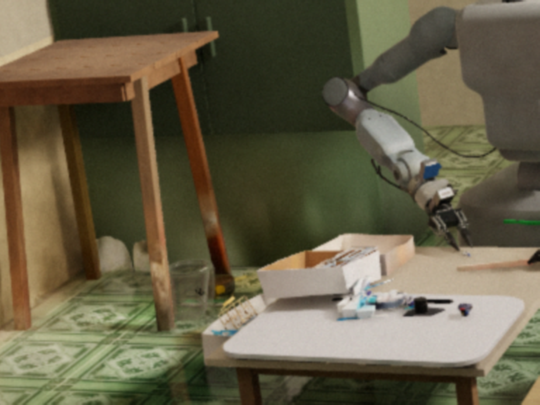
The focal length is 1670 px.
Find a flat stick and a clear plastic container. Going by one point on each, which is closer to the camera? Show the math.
Flat stick: pixel (509, 263), depth: about 400.6 cm
Clear plastic container: pixel (200, 294), depth: about 470.1 cm
Depths: 400.6 < 470.1
Answer: flat stick
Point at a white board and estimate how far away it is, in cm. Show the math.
Location: (325, 339)
Opposite edges: (244, 326), (506, 332)
Size in the image = sqrt((506 - 244)^2 + (332 - 326)^2) = 262 px
Actual size: about 60.2 cm
Depth = focal length * actual size / size in the image = 1670 * 60.2 / 262 = 383.7 cm
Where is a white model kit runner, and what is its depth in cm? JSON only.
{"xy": [373, 248], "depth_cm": 392.4}
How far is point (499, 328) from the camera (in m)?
3.55
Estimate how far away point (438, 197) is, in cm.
418.6
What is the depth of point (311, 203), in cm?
496.5
